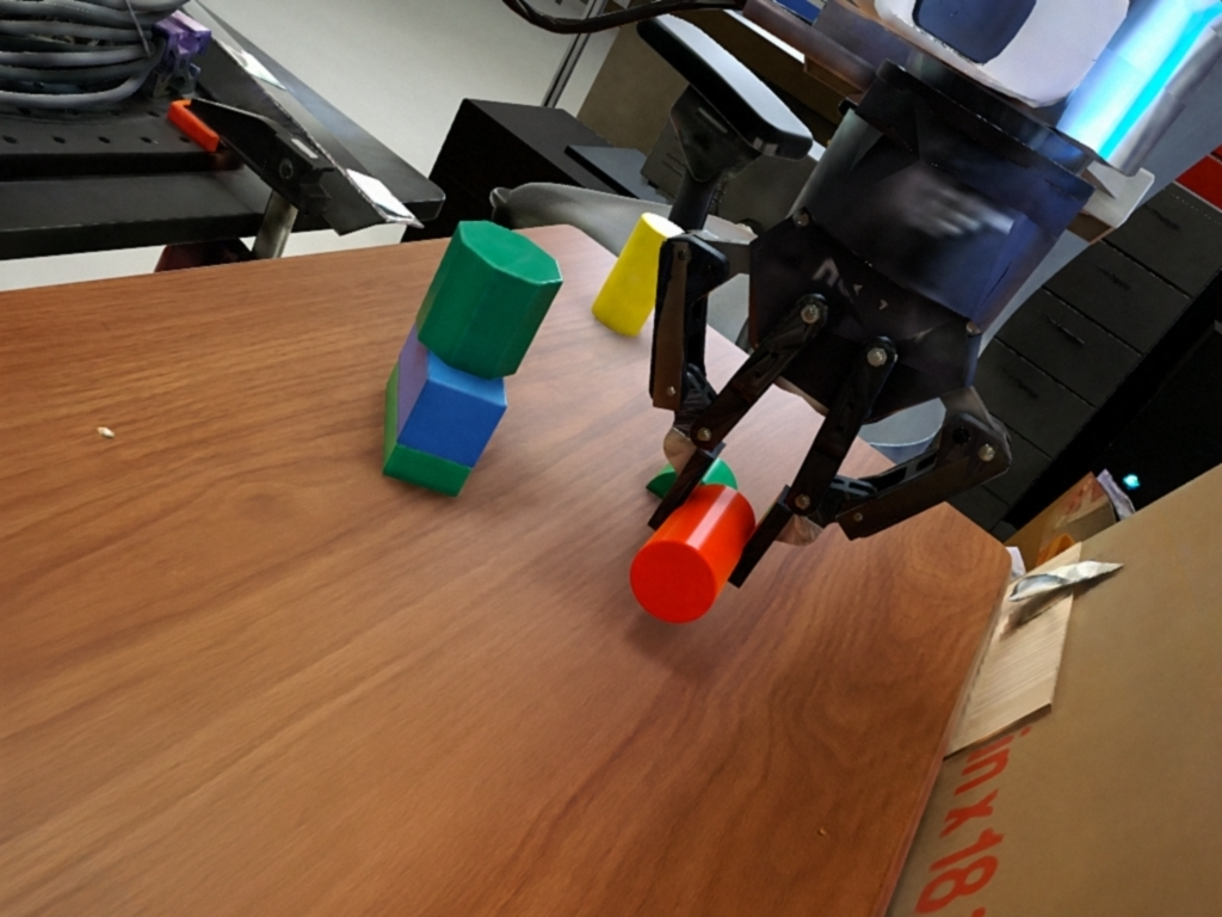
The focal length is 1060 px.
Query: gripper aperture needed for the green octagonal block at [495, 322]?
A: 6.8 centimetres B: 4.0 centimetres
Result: B
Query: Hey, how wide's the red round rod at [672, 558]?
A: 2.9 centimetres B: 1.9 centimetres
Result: A
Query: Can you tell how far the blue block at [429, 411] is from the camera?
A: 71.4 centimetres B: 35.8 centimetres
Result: B
